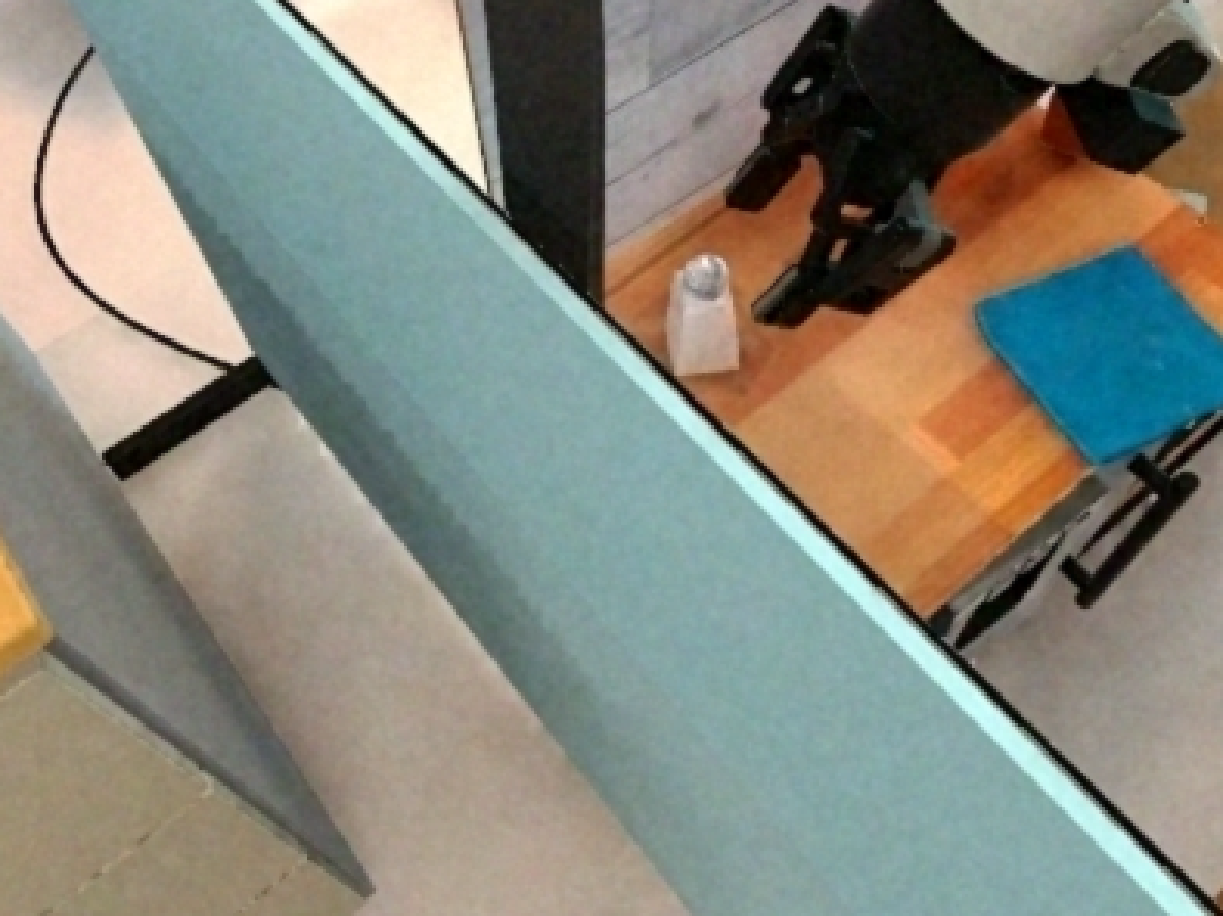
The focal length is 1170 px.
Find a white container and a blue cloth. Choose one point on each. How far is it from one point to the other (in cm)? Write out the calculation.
White container: pixel (693, 315), depth ≈ 58.6 cm
Blue cloth: pixel (1119, 346), depth ≈ 61.0 cm
Difference in the image plane ≈ 22.5 cm
Depth difference = 61.0 - 58.6 = 2.4 cm
Distance = √(difference in the image plane² + depth difference²) = √(22.5² + 2.4²) = 22.6 cm
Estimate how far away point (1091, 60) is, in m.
0.418
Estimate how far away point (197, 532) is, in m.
1.196
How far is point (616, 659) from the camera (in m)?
0.589
